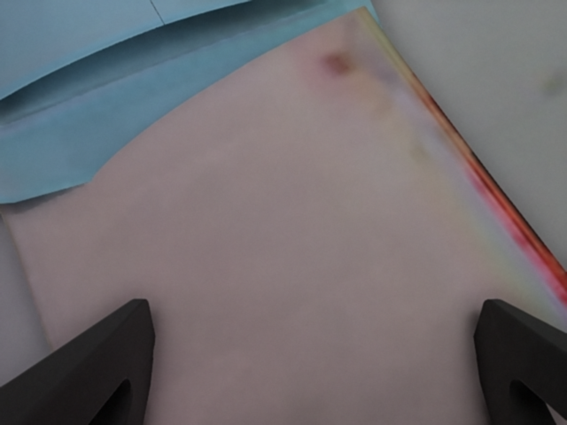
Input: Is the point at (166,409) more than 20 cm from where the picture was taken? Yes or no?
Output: No.
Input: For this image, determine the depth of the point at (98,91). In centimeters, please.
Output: ~10.0 cm.
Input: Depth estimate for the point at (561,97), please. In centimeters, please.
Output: ~11.4 cm.
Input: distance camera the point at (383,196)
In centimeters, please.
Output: ~9.9 cm.
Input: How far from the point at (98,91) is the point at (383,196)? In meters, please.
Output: ~0.071 m.
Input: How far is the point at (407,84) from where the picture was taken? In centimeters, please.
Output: ~10.9 cm.
